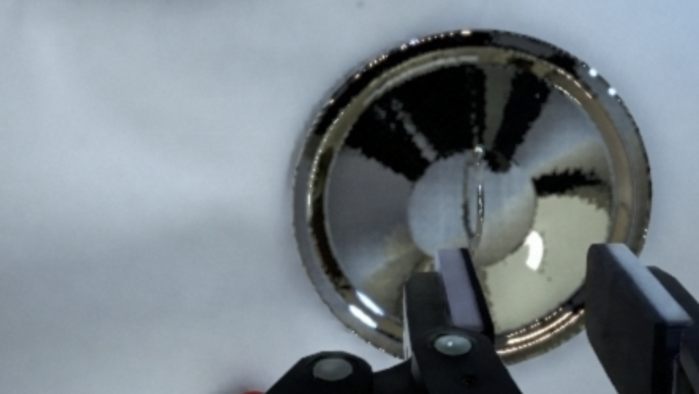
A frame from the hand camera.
The lateral move that lines the hand up with pixel 256,220 is 6 cm to the left.
The arm's lateral step to align the jaws with pixel 128,258 is 10 cm to the left.
The gripper's remaining advance to be level with pixel 128,258 is 6 cm.
The forward offset of pixel 256,220 from the gripper's fingertips along the gripper's pointing direction is 6 cm.
